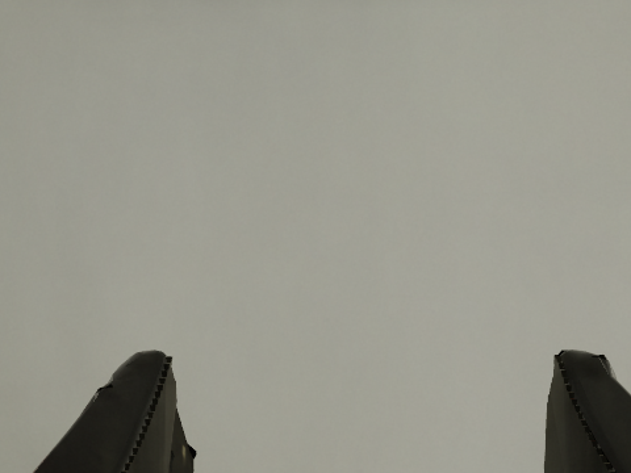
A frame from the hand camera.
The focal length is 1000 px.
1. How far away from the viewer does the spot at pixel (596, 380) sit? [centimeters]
About 9.7 centimeters.
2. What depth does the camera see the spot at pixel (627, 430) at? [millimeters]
About 88 millimeters.
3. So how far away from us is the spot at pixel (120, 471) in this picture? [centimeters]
About 8.4 centimeters.
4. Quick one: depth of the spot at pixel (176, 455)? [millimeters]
About 106 millimeters.
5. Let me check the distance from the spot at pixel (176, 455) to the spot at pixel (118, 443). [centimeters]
About 1.9 centimeters.
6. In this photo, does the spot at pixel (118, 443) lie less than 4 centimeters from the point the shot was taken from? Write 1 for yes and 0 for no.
0
